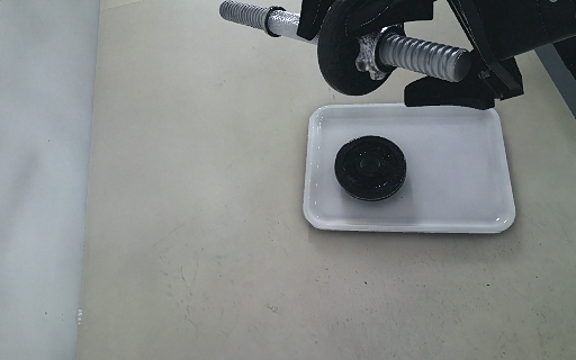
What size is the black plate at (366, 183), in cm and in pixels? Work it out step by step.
Real size ~ 9.2 cm
Edges: (335, 161), (405, 173)
Size in the image = sqrt((405 - 335)**2 + (173 - 161)**2) = 71 px
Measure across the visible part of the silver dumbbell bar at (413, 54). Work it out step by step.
Real size ~ 7.5 cm
Edges: (380, 48), (470, 67)
Size in the image = sqrt((470 - 380)**2 + (67 - 48)**2) = 92 px
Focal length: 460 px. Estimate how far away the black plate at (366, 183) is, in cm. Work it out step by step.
Depth = focal length * real size / size in the image = 460 * 9.2 / 71 = 59.6 cm
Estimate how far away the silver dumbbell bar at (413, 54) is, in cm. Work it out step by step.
Depth = focal length * real size / size in the image = 460 * 7.5 / 92 = 37.5 cm
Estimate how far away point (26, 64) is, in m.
0.603
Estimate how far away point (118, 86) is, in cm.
78.7
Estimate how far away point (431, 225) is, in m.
0.576
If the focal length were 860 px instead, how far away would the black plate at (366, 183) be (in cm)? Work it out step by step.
Depth = focal length * real size / size in the image = 860 * 9.2 / 71 = 111.4 cm
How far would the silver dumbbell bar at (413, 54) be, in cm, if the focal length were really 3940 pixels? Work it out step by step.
Depth = focal length * real size / size in the image = 3940 * 7.5 / 92 = 321.2 cm
